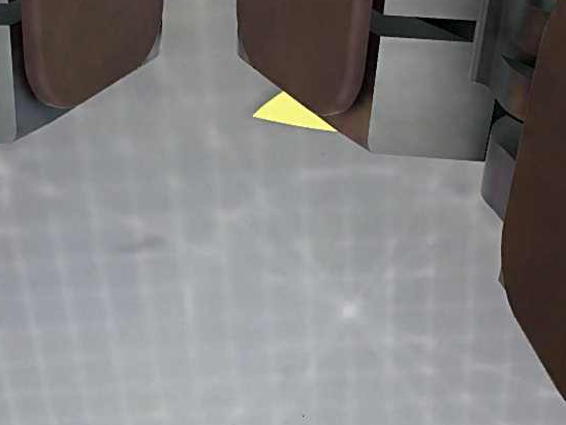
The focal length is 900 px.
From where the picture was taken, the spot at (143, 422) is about 24.5 cm away.
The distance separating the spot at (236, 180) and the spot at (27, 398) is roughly 8.6 cm.
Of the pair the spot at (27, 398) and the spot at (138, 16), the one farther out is the spot at (27, 398).
